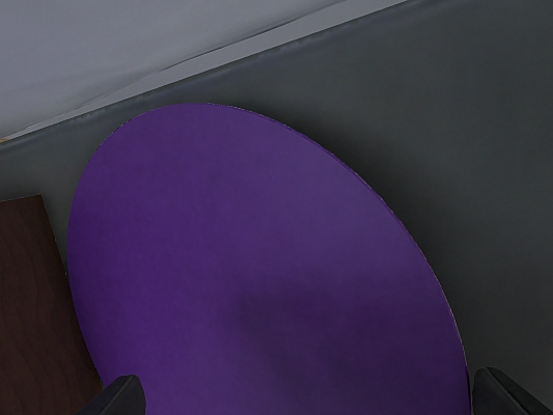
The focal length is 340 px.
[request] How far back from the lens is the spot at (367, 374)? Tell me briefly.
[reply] I'd estimate 10.8 cm.
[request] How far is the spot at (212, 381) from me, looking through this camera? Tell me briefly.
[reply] 15.0 cm or so.
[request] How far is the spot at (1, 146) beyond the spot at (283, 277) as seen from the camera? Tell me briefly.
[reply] The spot at (1, 146) is farther by 7.3 cm.
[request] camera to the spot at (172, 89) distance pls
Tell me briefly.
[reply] Around 14.9 cm.
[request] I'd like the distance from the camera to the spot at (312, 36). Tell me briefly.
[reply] Depth: 12.6 cm.
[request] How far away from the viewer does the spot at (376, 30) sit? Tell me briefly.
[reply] I'd estimate 11.8 cm.
